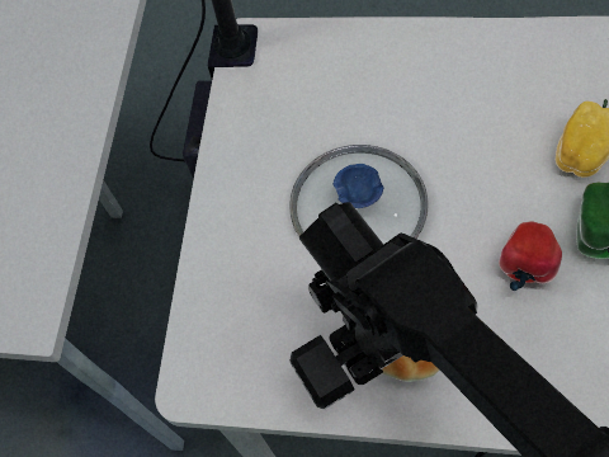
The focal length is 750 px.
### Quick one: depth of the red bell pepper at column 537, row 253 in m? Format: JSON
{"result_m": 0.839}

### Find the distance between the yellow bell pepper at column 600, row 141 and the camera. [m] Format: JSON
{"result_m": 0.904}

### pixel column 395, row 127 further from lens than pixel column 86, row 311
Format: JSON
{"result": false}

